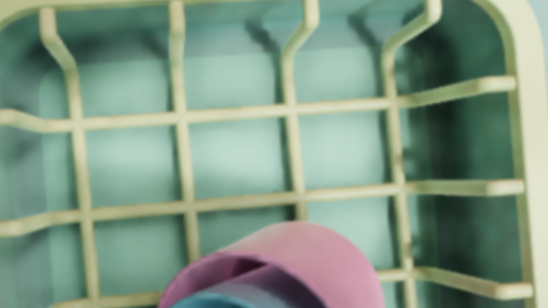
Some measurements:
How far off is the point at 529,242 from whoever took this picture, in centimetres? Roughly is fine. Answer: 18
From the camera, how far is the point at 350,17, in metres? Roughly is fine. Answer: 0.21
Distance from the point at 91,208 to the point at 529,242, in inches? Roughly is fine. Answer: 4
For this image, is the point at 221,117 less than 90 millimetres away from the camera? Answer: No
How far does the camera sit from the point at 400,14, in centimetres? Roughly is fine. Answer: 21
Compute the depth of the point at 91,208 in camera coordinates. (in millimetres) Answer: 198
